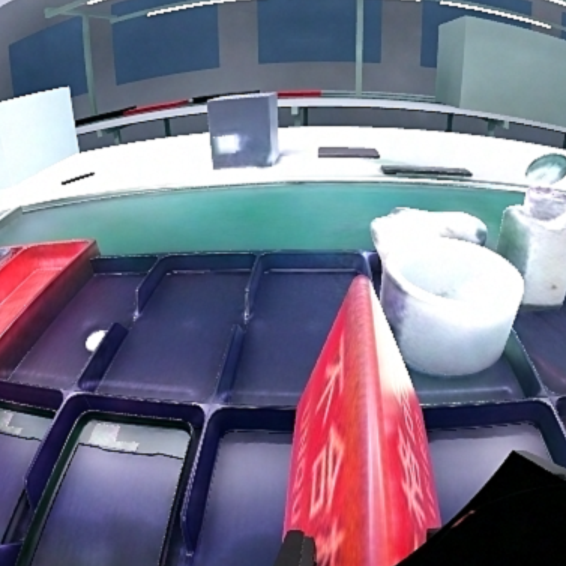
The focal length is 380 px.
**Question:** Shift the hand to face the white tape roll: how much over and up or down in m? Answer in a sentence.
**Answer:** Move 0.058 m to the right and 0.064 m up to align with the white tape roll.

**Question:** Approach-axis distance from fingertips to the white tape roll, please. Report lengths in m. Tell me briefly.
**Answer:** Approximately 0.125 m.

